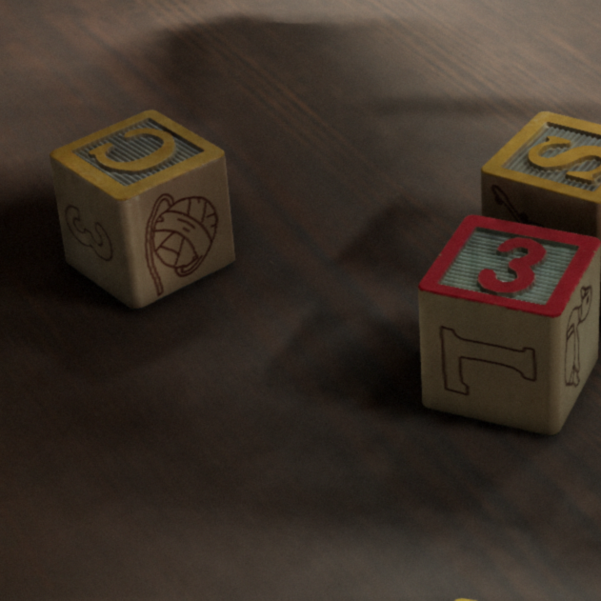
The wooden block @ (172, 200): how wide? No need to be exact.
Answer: About 4 centimetres.
